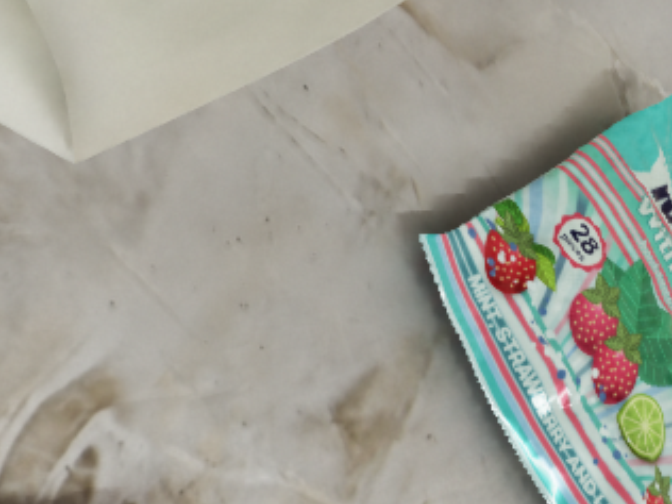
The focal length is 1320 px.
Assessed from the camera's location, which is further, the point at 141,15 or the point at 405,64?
the point at 405,64

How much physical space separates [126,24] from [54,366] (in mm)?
199

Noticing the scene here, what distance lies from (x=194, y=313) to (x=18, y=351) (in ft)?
0.171

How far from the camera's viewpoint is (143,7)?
0.133m

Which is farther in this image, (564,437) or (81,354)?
(564,437)

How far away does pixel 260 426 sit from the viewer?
35.5cm

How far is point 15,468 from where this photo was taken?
306 millimetres

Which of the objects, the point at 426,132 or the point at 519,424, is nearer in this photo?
the point at 519,424

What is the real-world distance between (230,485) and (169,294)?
0.171 ft

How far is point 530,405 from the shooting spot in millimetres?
404

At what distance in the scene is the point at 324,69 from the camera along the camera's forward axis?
0.404 m

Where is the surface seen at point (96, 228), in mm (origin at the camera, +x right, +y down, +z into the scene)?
(-60, -6, 336)

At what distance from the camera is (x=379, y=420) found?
38.4 centimetres

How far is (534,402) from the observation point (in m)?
0.405

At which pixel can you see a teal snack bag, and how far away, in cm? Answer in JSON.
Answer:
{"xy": [594, 339], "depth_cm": 42.0}

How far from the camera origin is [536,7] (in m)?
0.488

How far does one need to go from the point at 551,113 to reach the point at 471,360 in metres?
0.122

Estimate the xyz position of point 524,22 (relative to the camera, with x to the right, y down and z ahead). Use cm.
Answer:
(6.9, -8.4, 48.0)
